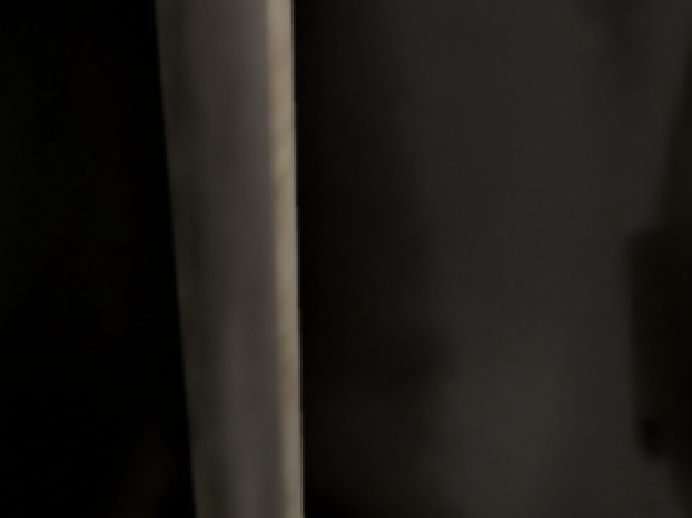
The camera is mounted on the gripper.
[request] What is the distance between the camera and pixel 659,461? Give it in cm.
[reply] 7.8 centimetres
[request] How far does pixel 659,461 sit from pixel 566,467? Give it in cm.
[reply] 0.5 centimetres
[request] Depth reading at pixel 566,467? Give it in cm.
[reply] 7.9 centimetres
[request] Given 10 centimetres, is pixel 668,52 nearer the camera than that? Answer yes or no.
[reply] Yes
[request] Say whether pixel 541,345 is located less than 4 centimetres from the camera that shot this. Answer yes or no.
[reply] No
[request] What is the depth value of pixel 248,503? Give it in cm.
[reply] 6.3 centimetres
